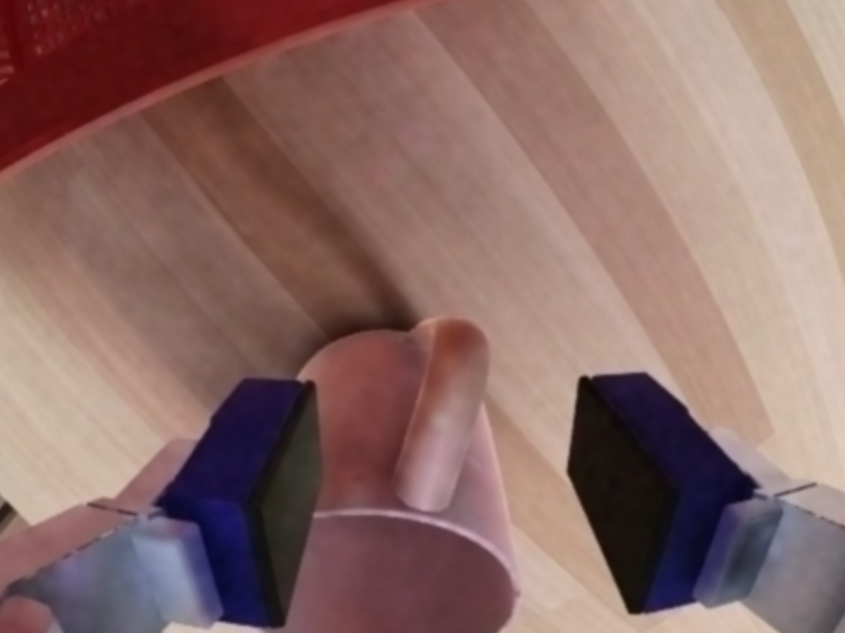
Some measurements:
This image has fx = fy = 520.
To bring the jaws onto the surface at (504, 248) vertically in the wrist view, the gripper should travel 1.0 centimetres up.
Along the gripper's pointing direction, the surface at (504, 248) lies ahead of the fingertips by 11.8 centimetres.
